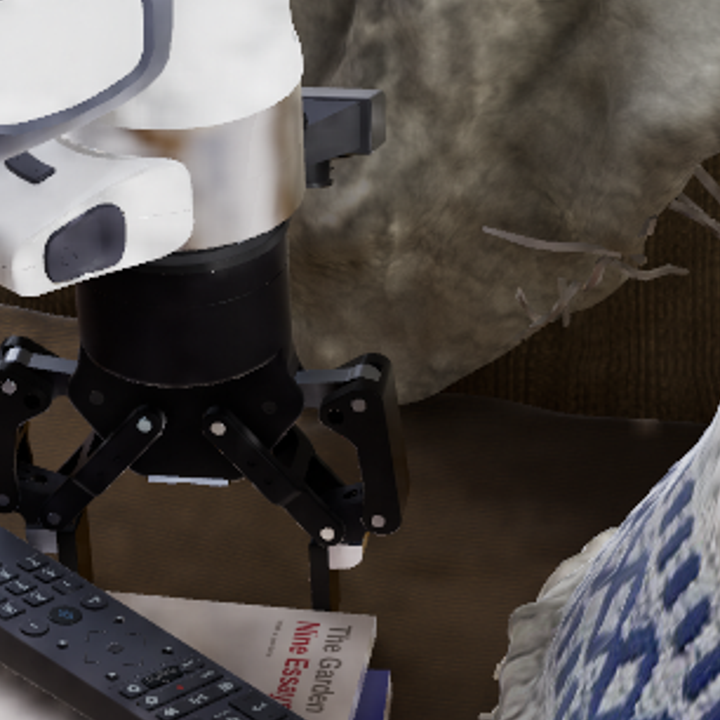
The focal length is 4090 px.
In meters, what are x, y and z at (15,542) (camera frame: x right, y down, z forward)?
(-0.123, 0.065, 1.455)

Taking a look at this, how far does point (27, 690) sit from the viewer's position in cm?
141.3

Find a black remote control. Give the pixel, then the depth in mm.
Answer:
(116, 688), 1376 mm

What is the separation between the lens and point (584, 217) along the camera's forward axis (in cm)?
154.6

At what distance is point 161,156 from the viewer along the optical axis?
1339 mm

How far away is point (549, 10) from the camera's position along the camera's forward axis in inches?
60.04

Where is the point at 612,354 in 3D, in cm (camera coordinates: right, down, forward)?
(10.3, -0.2, 166.9)

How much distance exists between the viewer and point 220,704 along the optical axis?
1371 mm

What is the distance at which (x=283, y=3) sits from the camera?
52.97 inches

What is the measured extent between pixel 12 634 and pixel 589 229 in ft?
0.95

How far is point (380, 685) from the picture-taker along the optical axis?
4.694 feet

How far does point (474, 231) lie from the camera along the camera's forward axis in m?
1.58

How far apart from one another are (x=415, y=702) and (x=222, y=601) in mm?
88

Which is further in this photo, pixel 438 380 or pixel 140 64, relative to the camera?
pixel 438 380

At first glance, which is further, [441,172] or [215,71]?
[441,172]

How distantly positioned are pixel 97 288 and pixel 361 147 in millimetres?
119

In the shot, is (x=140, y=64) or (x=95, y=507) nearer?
(x=140, y=64)

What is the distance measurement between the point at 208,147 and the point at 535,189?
0.26 m
